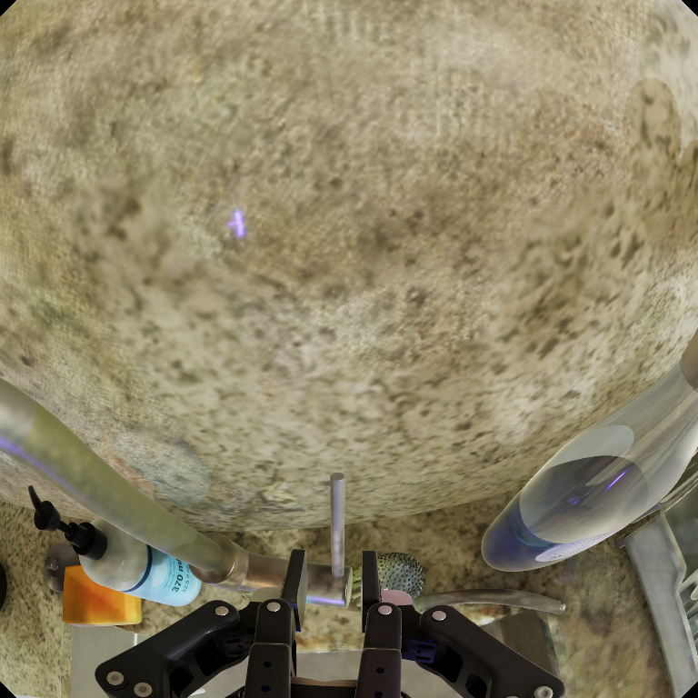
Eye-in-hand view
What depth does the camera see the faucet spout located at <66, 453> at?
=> about 3.2 in
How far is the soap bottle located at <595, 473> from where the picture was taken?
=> about 4.7 in
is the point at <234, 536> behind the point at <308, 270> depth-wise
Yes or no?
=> yes
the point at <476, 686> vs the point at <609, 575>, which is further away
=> the point at <609, 575>
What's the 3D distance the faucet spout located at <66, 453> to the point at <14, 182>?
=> about 3.9 in
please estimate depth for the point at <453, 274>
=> about 4.6 in
